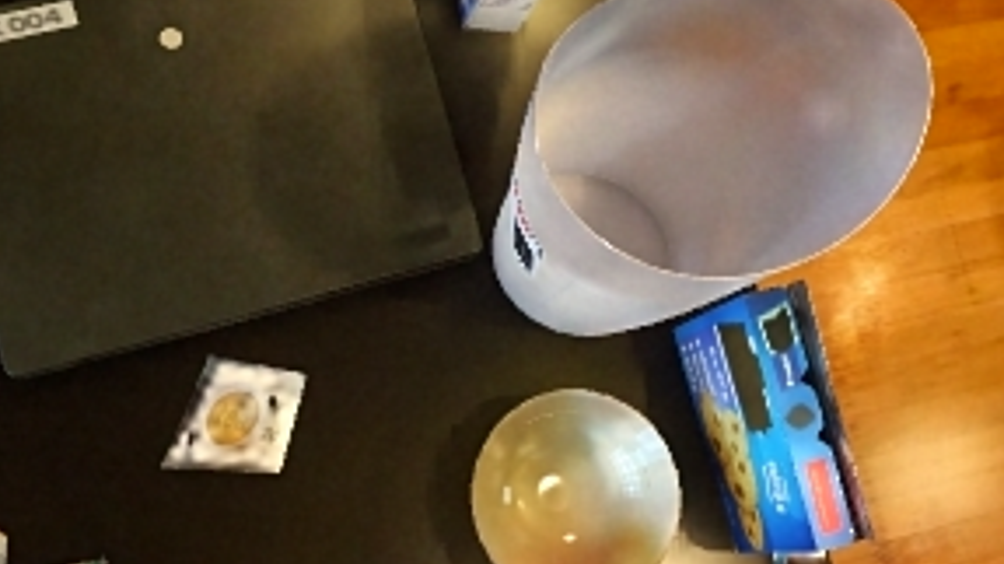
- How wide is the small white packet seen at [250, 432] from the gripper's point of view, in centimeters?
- 8.3 centimetres
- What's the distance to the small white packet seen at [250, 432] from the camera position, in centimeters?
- 95.0 centimetres
